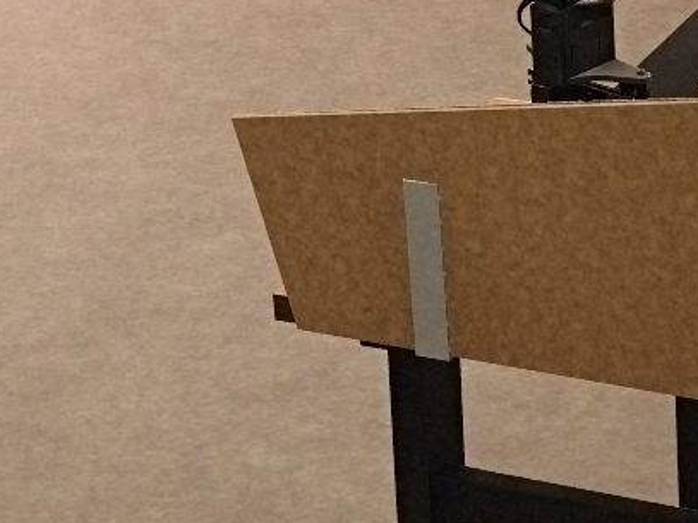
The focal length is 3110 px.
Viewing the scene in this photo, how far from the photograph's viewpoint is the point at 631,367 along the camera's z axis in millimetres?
1912

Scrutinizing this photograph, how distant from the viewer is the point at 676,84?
2389 mm

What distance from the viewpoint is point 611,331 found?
190.7cm

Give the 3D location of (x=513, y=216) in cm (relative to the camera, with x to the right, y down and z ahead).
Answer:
(10.1, -2.7, 190.5)

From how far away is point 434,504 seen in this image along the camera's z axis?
2.129 meters

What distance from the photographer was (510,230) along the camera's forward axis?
191.0cm

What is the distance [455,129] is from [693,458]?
0.768 metres

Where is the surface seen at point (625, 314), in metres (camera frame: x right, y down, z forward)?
(0.168, 0.032, 1.897)

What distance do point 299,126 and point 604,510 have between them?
34.0cm

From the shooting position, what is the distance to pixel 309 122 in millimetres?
1947

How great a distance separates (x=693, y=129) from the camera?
71.64 inches

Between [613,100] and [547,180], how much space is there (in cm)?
7.1

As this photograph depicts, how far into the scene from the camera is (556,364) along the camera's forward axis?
6.355 ft

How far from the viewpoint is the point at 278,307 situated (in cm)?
202.9

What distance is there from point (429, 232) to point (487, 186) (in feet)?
0.182

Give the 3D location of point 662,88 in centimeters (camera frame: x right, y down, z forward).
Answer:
(24.0, -13.2, 238.5)

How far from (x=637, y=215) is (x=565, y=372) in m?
0.127

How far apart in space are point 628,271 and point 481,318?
112 mm
